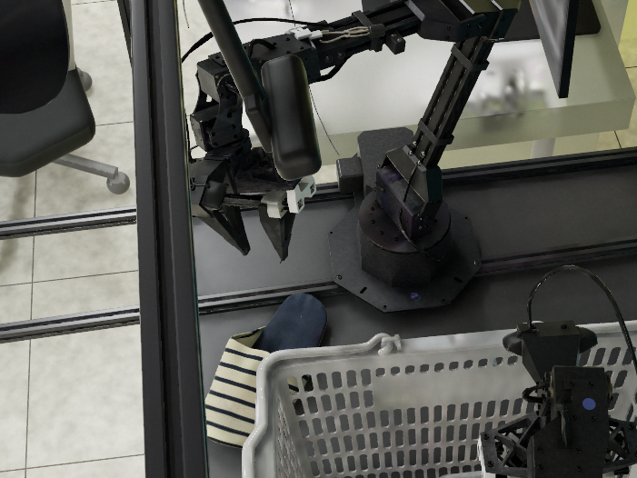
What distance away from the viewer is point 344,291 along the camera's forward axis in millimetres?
1689

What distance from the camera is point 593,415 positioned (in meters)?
1.045

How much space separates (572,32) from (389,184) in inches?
14.73

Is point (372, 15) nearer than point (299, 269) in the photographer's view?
Yes

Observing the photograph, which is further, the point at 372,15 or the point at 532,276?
the point at 532,276

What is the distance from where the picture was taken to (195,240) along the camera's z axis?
176.0 cm

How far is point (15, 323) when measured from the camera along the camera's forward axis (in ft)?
5.434

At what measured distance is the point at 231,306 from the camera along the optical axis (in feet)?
5.509

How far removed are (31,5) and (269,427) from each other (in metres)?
0.924

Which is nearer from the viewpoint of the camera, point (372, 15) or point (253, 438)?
point (253, 438)

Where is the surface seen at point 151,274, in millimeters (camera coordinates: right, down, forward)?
(-61, 13, 448)

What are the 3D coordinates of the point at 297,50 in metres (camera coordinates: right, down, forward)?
(-0.022, -0.196, 1.270)

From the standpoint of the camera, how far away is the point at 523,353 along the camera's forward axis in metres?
1.186

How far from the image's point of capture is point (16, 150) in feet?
7.384

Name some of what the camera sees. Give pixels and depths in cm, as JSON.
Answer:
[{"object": "grey shopping basket", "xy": [450, 382], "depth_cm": 138.0}]

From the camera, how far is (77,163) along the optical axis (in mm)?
2742

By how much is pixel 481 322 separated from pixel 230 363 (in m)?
0.349

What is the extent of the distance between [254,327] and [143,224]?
3.961 ft
